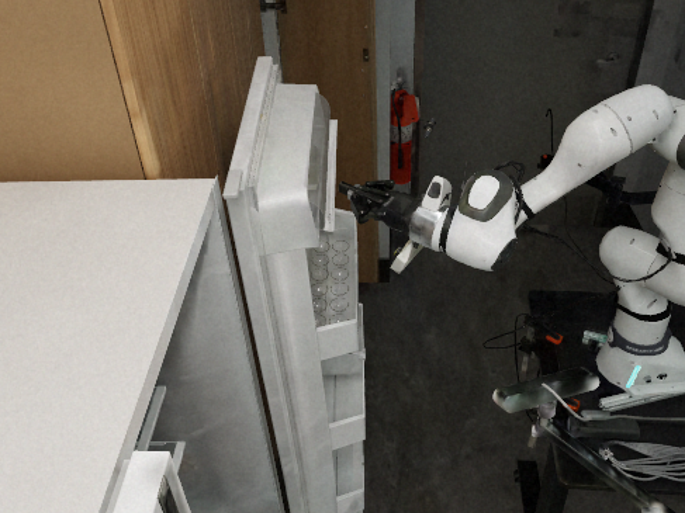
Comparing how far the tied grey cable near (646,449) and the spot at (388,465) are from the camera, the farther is the spot at (388,465).
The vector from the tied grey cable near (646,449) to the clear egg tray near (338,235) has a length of 87 centimetres.
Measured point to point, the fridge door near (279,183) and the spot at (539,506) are 152 centimetres apart.
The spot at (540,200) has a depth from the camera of 133 centimetres.
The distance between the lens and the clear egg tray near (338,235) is 178 centimetres.
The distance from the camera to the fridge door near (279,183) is 125 centimetres.
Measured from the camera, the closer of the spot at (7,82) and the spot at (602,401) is the spot at (7,82).
